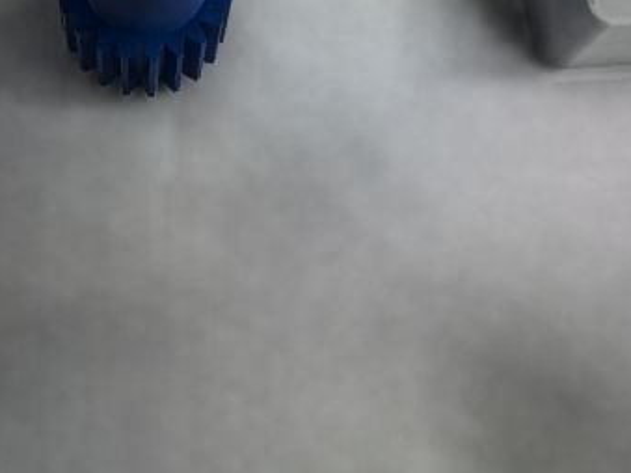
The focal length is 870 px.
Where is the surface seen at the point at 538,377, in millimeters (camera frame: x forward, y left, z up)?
(115, -28, -18)

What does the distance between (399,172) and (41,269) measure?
0.161 ft

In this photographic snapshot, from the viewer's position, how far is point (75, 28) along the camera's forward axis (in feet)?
0.356

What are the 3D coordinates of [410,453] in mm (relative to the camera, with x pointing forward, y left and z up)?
(109, -11, -27)

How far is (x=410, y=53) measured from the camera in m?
0.124

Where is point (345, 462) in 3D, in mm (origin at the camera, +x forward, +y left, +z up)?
(107, -4, -28)

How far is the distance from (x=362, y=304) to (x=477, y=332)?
15 millimetres

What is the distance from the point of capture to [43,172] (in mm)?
109

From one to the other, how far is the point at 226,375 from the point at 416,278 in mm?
28

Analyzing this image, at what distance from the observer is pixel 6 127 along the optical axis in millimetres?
110

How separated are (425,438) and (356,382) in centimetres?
1.1

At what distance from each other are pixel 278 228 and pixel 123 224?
2.0 centimetres

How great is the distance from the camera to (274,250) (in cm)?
11.3

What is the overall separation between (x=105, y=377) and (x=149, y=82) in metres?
0.038

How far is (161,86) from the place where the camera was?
4.56 inches

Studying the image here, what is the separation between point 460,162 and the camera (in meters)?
0.121

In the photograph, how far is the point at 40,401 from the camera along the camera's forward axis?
102mm

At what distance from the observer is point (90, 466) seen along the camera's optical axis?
0.101 meters
